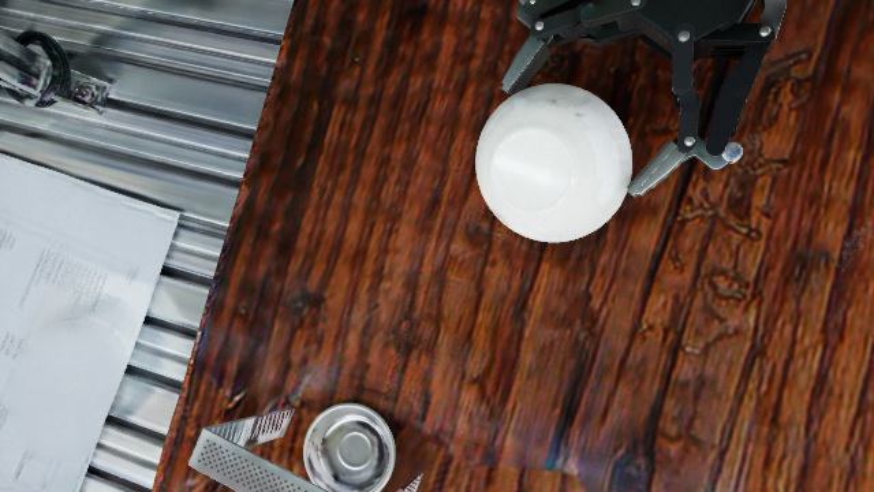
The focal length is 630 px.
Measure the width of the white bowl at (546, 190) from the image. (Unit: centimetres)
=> 9.4 cm
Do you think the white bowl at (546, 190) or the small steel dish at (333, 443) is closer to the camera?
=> The white bowl
